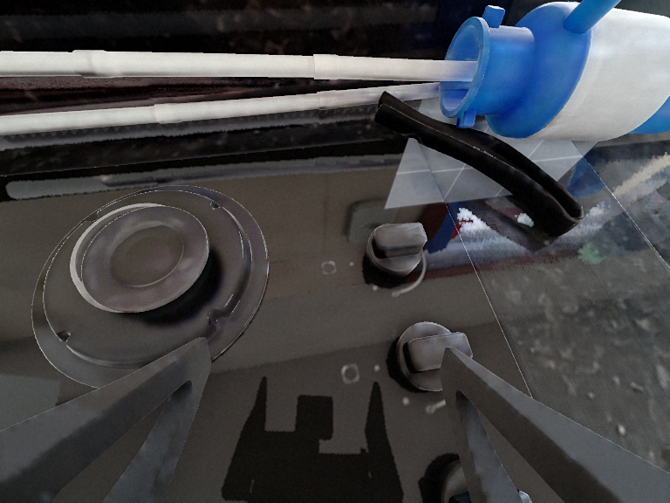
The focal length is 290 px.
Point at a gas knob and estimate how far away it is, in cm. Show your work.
Position in the image: (395, 246)
Endpoints: (366, 250), (423, 250)
Span in pixels = 423 - 366 = 57 px
True span ~ 3.7 cm
Distance from the camera = focal length * true span / span in pixels = 290 * 3.7 / 57 = 18.8 cm
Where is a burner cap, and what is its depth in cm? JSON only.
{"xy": [167, 250], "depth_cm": 16.8}
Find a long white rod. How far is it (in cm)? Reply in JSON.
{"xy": [58, 120], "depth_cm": 25.0}
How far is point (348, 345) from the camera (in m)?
0.18
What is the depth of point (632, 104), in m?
0.22
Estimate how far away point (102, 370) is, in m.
0.16
